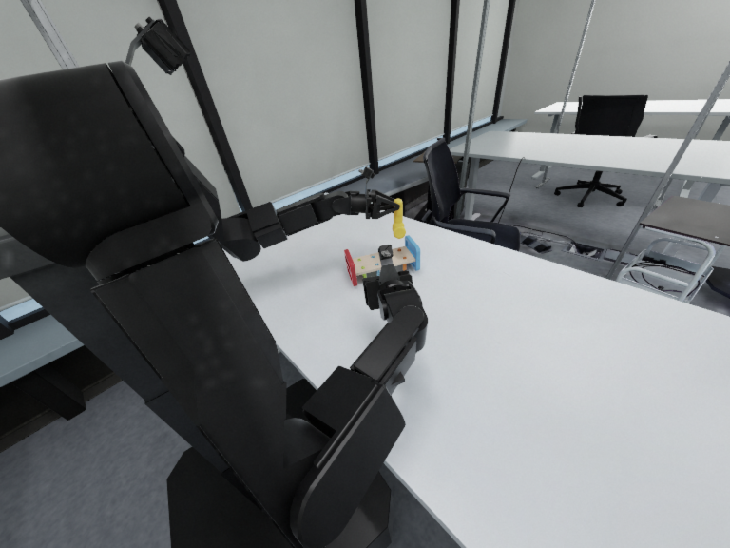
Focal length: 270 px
Prompt: Compute the depth of point (626,158) in camera coordinates. No need to be exact.
Response: Its depth is about 159 centimetres.

Prompt: Estimate, in the real 3D scene, the distance from the peg bench at (363,263) to point (282,479). No need to be exact.
Response: About 70 centimetres apart.

Prompt: What depth would a depth sensor at the camera report for point (282,479)? No need to be exact.
Response: Depth: 27 centimetres.

Prompt: Compute the depth of the peg bench at (363,263) in camera coordinates. No need to be exact.
Response: Somewhere near 92 centimetres.

Prompt: Would you say point (437,236) or point (529,297) is farther from the camera?
Response: point (437,236)

Prompt: what depth is point (406,254) at
No need to be exact.
Response: It's about 93 centimetres away.

Prompt: I'm wondering how far point (437,236) is from point (104,244). No need to be exact.
Response: 104 centimetres or so.

